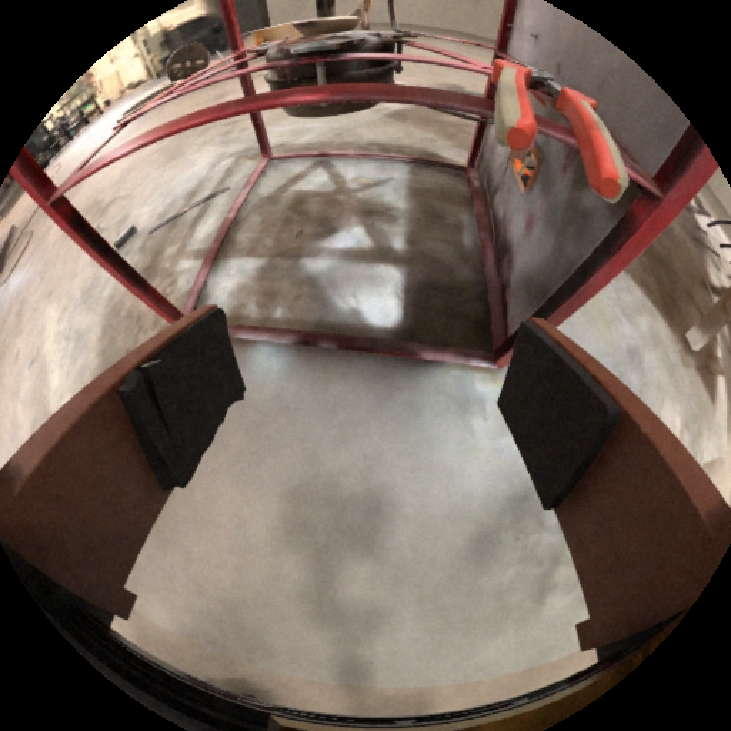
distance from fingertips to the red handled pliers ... 4 inches.
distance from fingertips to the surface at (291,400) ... 15 inches.
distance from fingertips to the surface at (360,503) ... 14 inches.
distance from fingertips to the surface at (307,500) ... 15 inches.
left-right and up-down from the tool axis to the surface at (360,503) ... Left: 1 inch, then down: 13 inches.
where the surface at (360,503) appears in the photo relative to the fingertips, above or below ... Below.
